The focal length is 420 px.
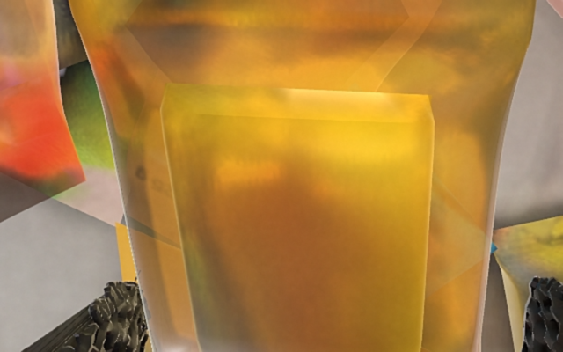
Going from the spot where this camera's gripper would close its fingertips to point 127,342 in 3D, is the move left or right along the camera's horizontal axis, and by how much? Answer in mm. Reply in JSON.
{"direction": "left", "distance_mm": 44}

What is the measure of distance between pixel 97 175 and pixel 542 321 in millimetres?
117

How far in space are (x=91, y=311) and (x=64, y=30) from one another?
59mm

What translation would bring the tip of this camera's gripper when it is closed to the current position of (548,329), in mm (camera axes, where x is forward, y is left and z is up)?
(-10, -44, -3)

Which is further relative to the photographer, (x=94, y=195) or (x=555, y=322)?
(x=94, y=195)

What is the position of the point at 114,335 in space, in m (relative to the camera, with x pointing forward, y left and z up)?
(0.080, 0.032, -0.031)

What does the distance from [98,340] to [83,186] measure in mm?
62

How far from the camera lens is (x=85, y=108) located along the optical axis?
11.0 cm

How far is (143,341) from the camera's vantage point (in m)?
0.10

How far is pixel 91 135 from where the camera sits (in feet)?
0.37

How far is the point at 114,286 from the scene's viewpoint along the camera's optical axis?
8.3 centimetres

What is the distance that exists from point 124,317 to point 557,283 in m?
0.09

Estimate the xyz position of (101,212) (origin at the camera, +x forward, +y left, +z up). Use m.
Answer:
(0.126, 0.054, -0.011)

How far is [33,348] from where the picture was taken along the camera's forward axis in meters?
0.07

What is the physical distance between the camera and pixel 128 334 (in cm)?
8.9

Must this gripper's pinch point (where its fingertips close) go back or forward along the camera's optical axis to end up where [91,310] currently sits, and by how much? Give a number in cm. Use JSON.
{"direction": "back", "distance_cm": 2.3}

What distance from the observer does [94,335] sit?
7.2cm

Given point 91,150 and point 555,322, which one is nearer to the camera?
point 555,322

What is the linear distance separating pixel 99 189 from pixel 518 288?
0.12m

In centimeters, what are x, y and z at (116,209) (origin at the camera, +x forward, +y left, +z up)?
(12.5, 4.9, -1.0)

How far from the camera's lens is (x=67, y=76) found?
108 mm

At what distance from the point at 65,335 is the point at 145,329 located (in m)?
0.03

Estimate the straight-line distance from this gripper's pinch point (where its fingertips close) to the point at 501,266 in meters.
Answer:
0.05

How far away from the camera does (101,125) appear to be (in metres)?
0.11

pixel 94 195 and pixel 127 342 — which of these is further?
pixel 94 195
